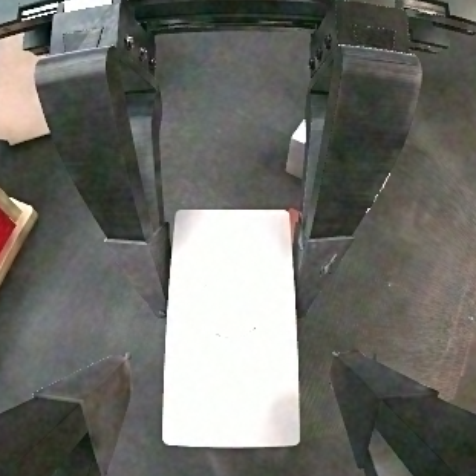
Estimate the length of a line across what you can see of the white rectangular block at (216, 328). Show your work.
Physical span ≈ 3.5 cm
Edges: (167, 328), (296, 328)
Span in pixels = 296 − 167 = 129 px
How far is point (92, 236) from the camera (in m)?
0.22
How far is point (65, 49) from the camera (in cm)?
7.2
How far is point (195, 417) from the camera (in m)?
0.08
